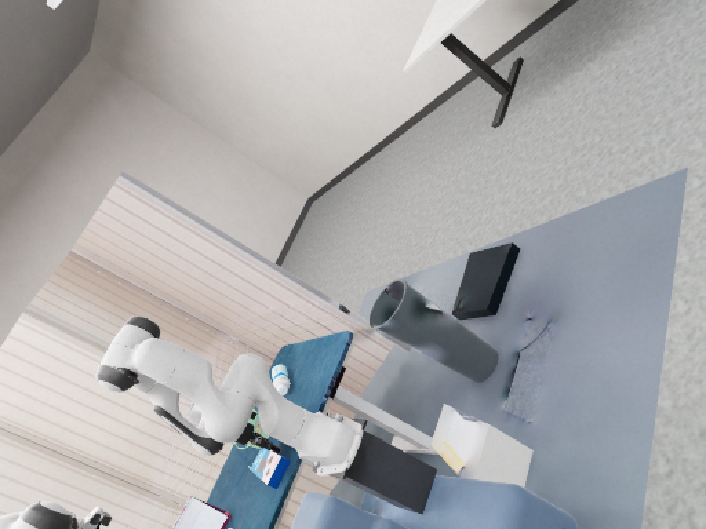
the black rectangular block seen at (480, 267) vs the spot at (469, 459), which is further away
the black rectangular block seen at (480, 267)
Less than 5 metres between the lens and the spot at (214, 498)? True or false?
true
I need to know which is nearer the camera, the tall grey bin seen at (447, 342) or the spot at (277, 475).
the spot at (277, 475)
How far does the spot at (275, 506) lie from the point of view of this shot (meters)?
1.82 metres
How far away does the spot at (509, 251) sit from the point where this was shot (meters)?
2.80 metres
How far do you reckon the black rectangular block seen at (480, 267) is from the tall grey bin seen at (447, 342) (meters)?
0.67 metres
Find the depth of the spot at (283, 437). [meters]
1.62 metres
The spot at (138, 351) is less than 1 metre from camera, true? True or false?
false
